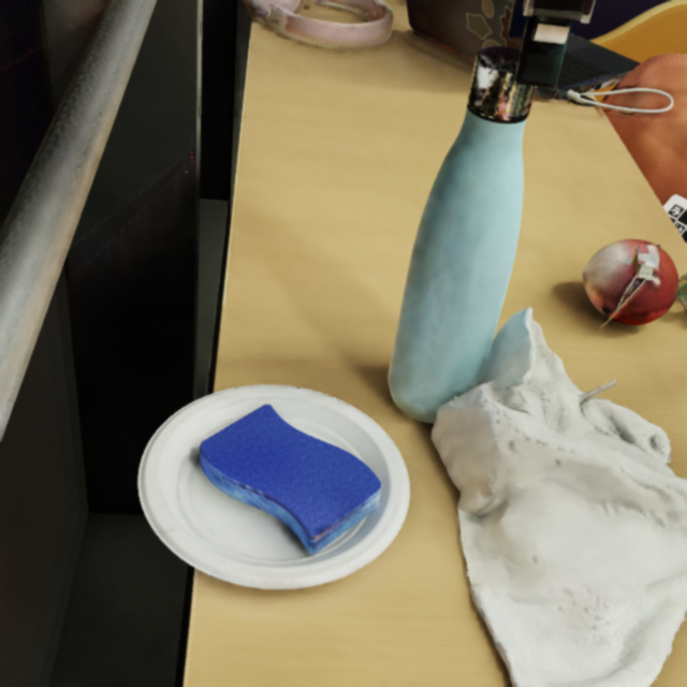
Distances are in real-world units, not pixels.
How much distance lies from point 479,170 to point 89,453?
983 mm

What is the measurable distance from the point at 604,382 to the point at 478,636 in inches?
10.75

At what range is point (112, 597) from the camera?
52.14 inches

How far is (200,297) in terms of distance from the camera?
1.917m

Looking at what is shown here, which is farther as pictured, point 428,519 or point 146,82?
point 146,82

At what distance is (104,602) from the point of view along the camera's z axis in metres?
1.316

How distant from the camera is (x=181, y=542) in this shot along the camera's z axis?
52.6cm

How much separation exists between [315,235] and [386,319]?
5.33 inches

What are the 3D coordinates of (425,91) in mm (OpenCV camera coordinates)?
(104, -318, 1130)

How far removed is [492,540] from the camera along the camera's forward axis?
55.8 cm

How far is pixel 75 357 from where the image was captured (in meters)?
1.238

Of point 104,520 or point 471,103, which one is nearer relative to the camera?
point 471,103

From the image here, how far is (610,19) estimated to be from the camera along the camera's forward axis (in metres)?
2.001

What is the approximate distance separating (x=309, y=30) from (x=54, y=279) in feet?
2.697

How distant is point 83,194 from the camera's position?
1.760 feet

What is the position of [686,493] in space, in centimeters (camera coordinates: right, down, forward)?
(20.3, 8.8, 52.8)

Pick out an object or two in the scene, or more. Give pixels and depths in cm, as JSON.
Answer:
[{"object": "bottle", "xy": [478, 240], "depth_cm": 55.2}, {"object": "white cloth", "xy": [566, 610], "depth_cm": 52.1}, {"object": "blue sponge", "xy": [307, 480], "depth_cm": 56.2}]

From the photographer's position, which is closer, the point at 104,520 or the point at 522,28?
the point at 522,28
